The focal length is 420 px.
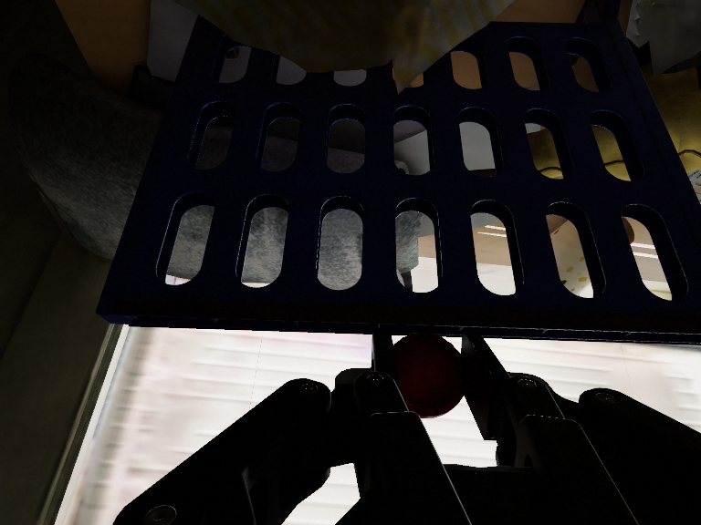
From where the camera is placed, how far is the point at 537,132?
335mm

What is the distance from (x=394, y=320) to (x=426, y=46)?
0.492 ft

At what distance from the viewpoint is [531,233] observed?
188 millimetres

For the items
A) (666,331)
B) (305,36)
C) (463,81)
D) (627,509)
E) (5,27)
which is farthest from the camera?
(5,27)

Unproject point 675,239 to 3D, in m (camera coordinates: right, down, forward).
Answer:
(0.144, -0.010, 0.186)

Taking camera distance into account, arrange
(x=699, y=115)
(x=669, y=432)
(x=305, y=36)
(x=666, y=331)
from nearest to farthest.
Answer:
(x=669, y=432)
(x=666, y=331)
(x=305, y=36)
(x=699, y=115)

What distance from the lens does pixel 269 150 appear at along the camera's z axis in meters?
0.36

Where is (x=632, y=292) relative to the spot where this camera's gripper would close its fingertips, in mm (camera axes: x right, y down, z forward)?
(88, -24, 9)

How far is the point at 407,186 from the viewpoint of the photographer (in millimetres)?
200

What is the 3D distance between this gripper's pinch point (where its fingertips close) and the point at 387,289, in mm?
30

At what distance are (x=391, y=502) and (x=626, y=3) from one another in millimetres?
352

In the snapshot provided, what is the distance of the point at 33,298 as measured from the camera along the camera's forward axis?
0.56 meters

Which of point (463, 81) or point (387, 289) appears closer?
point (387, 289)

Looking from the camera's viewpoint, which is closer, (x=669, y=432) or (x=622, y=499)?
(x=622, y=499)

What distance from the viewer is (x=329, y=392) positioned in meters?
0.11

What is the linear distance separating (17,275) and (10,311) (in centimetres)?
5.3

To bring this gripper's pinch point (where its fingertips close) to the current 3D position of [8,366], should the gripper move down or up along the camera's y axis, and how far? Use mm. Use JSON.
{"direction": "down", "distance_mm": 91}

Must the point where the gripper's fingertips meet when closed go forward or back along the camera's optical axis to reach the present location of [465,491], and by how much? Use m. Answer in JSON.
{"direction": "back", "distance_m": 0.083}

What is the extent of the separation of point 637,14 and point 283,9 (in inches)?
9.10

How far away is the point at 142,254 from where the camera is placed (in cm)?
18.2

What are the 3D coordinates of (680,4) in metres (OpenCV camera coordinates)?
(0.219, -0.172, 0.280)

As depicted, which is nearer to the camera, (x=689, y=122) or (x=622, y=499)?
(x=622, y=499)

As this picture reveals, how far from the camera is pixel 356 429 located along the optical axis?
0.370 feet

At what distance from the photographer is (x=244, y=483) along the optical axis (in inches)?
3.15

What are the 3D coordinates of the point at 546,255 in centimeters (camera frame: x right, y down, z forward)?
(8.5, -0.3, 18.2)

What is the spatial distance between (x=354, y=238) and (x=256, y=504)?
0.32 meters

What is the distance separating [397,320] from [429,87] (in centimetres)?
14.0
